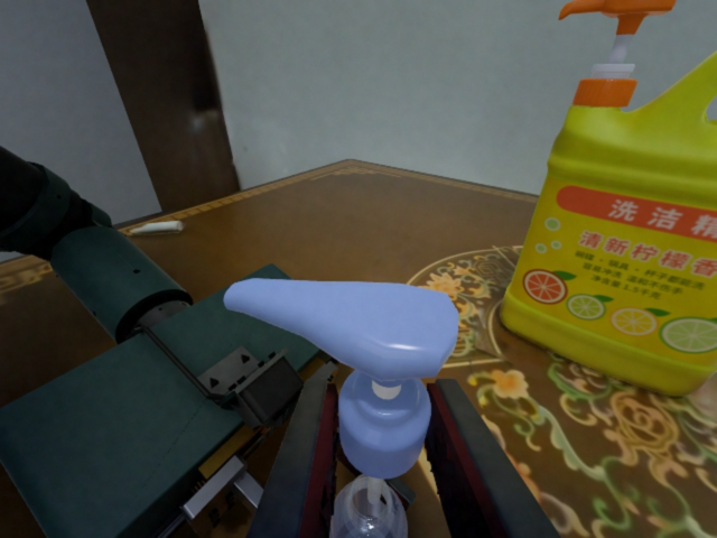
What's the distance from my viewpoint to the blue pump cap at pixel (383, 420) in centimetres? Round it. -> 6 centimeters
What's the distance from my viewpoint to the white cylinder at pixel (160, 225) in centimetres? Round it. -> 47 centimeters
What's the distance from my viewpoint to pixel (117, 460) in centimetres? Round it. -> 12 centimeters
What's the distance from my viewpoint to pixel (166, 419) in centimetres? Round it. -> 14 centimeters
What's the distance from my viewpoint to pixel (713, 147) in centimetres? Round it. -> 17 centimeters
